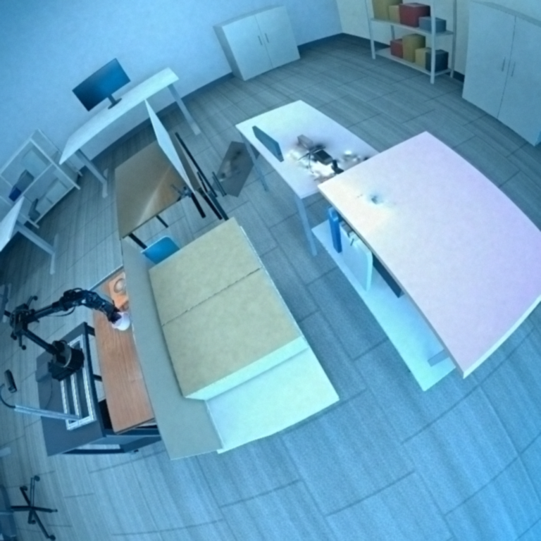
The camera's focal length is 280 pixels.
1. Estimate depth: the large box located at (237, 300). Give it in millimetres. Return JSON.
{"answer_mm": 810}
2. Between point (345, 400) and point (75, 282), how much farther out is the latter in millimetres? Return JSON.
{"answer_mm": 1024}
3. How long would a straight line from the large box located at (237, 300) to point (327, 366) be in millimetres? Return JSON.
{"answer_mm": 758}
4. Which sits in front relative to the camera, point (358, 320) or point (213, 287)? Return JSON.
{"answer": "point (213, 287)"}
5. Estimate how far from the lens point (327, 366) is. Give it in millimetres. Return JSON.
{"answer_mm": 1326}
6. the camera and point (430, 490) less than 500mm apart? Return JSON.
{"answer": false}
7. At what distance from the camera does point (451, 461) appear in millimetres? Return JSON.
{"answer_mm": 904}
